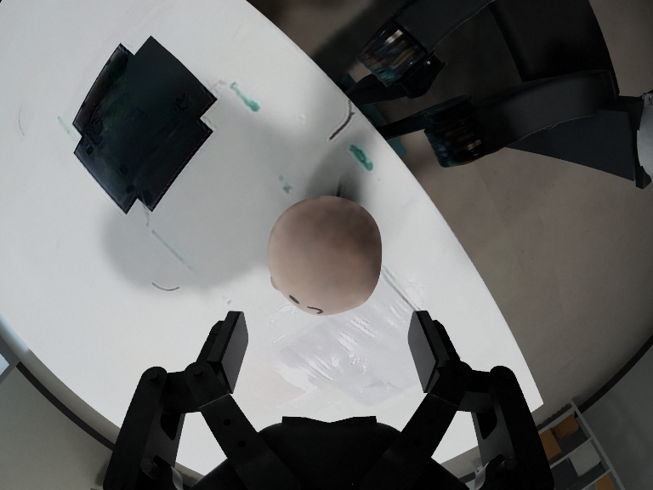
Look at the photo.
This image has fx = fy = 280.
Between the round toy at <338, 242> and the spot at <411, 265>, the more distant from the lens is the spot at <411, 265>.
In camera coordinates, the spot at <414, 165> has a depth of 94.8 centimeters.
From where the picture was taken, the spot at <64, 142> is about 20.4 centimeters away.
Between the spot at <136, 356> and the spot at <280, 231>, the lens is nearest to the spot at <280, 231>.
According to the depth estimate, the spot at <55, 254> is 25.9 centimeters from the camera.
